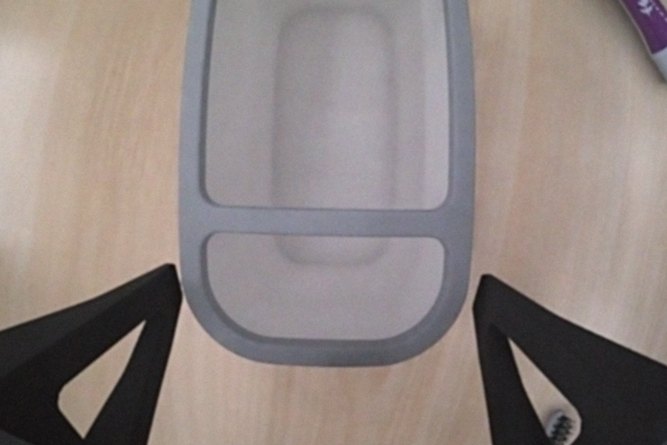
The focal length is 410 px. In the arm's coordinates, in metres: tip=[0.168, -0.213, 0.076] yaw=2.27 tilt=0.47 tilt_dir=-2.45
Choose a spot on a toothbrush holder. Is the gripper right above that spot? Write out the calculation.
Toothbrush holder: at (315, 155)
Where the gripper would land: (332, 241)
Offset right in the image ≈ -0.010 m
Offset up in the image ≈ 0.045 m
Image right, in the arm's axes = (cos(yaw), sin(yaw)) = (cos(2.27), sin(2.27)) = (-0.644, 0.765)
Image up, in the arm's axes = (-sin(yaw), cos(yaw)) = (-0.765, -0.644)
Move = offset right · image right + offset up · image up = -0.010 · (-0.644, 0.765) + 0.045 · (-0.765, -0.644) = (-0.028, -0.037) m
Target = tip + move = (0.168, -0.213) + (-0.028, -0.037) = (0.140, -0.250) m
Length of the move = √((-0.028)² + (-0.037)²) = 0.046 m
Lined up (within 0.02 m)? 0.046 ≥ 0.02, so no
